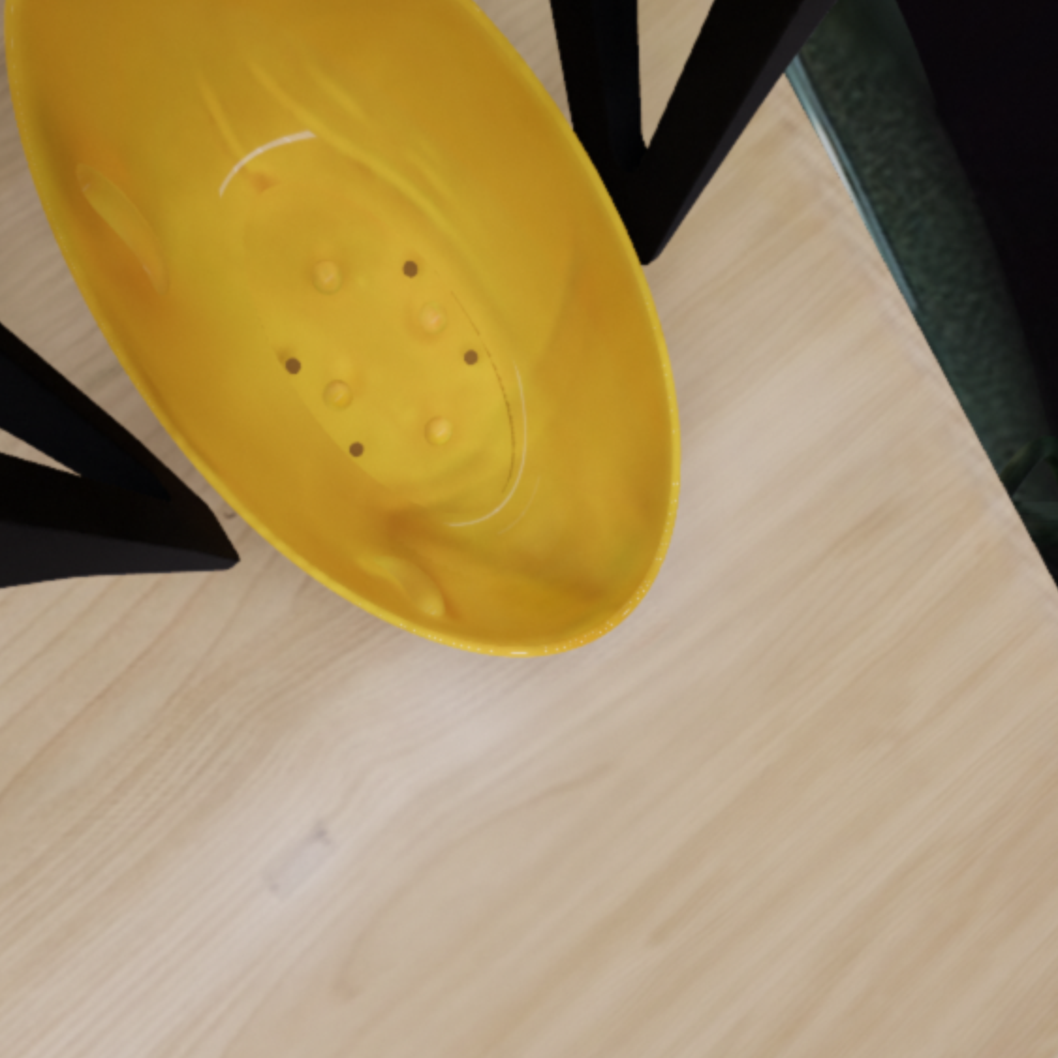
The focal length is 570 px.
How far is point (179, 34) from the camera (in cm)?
9.2
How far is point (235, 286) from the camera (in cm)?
11.1
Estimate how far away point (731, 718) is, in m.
0.171
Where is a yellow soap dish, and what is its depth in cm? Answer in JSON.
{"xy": [374, 147], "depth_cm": 10.8}
